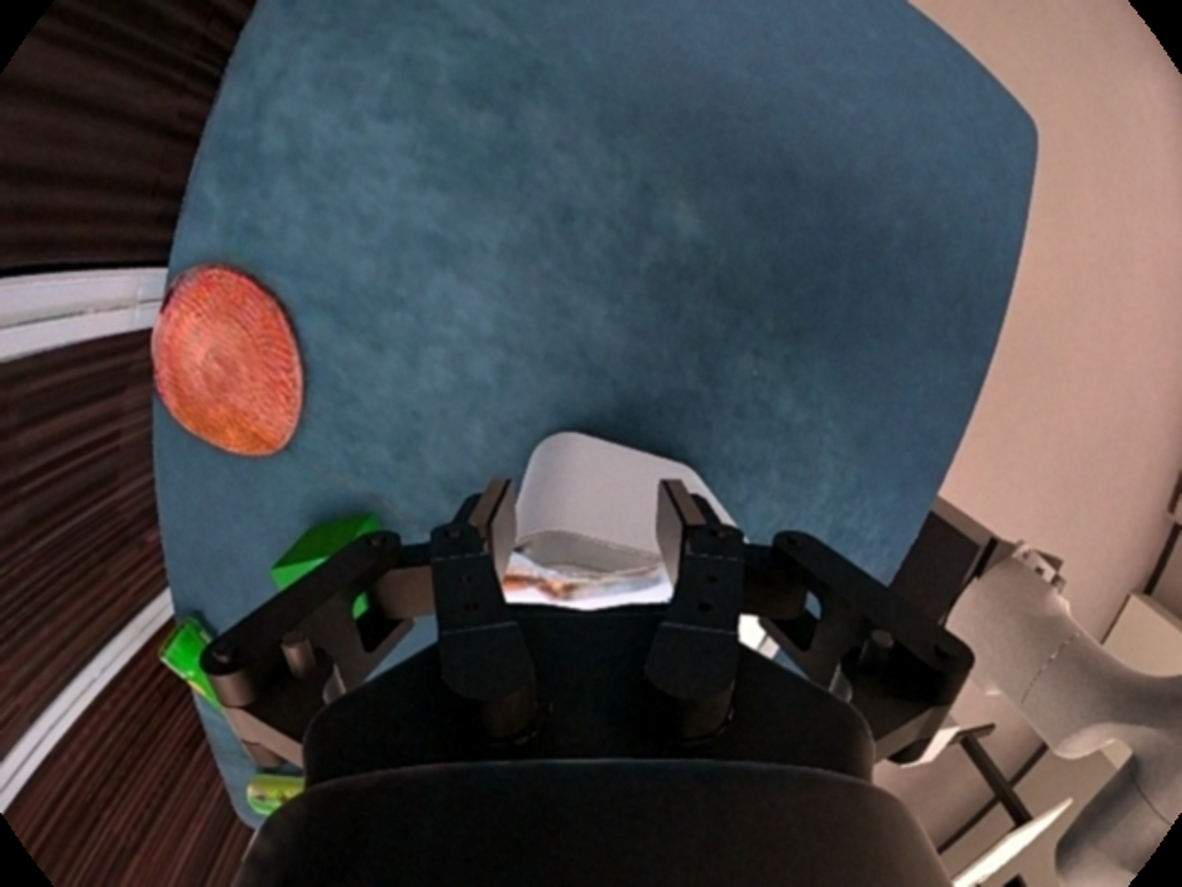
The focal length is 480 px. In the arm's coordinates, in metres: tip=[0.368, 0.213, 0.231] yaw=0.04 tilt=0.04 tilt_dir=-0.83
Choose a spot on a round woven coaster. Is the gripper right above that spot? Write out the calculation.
Round woven coaster: at (211, 331)
Going straight down, the gripper lands at: (578, 392)
Offset right in the picture: about -0.298 m
Offset up in the picture: about 0.062 m
Picture right, in the arm's axes = (cos(yaw), sin(yaw)) = (cos(0.04), sin(0.04)) = (0.999, 0.040)
Picture up, in the arm's axes = (-sin(yaw), cos(yaw)) = (-0.040, 0.999)
Move = offset right * picture right + offset up * picture up = -0.298 * (0.999, 0.040) + 0.062 * (-0.040, 0.999) = (-0.300, 0.050) m
Target = tip + move = (0.368, 0.213) + (-0.300, 0.050) = (0.068, 0.263) m
Length of the move = sqrt((-0.300)^2 + 0.050^2) = 0.304 m
Lined up (within 0.02 m)? 0.304 >= 0.02, so no
